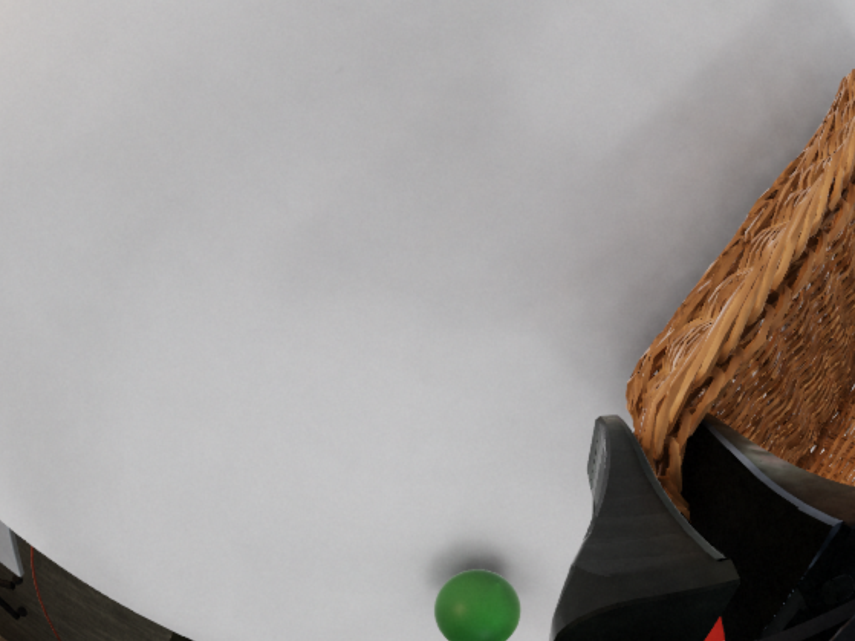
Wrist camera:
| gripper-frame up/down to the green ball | 4.3 inches down |
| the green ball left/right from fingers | 2.0 inches to the left |
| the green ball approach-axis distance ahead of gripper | 0.6 inches |
